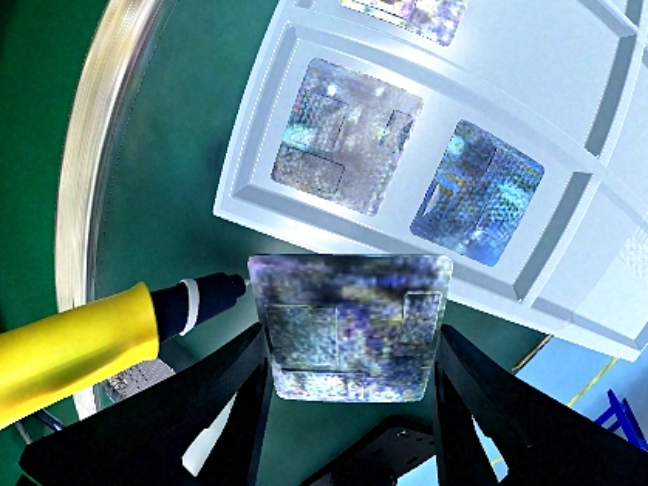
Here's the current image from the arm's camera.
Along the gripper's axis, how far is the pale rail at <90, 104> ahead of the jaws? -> 0.085 meters.
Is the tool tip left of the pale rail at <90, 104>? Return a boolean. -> False
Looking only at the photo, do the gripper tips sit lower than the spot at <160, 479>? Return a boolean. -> False.
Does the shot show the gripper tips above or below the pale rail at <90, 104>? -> Below.
